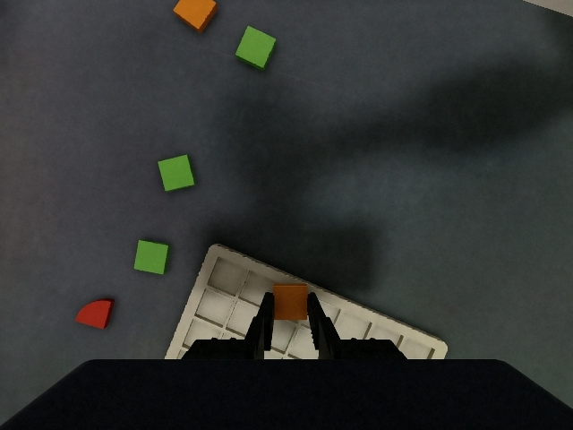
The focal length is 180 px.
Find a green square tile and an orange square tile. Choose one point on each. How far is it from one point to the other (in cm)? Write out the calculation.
Green square tile: at (172, 178), depth: about 15.5 cm
Orange square tile: at (286, 301), depth: about 13.5 cm
Difference in the image plane: about 13.8 cm
Depth difference = 15.5 - 13.5 = 2.0 cm
Straight-line distance = sqrt(difference in the image plane^2 + depth difference^2) = sqrt(13.8^2 + 2.0^2) = 13.9 cm
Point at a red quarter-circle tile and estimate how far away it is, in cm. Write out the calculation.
Location: (98, 311)
Edge pixels: (90, 325), (98, 299)
Span in pixels = sqrt((98 - 90)^2 + (325 - 299)^2) = 27 px
Actual span: about 2.4 cm
Distance from the camera = focal length * actual span / span in pixels = 180 * 2.4 / 27 = 16.0 cm
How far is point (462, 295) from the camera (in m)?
0.162
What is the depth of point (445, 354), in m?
0.156
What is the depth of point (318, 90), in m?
0.156
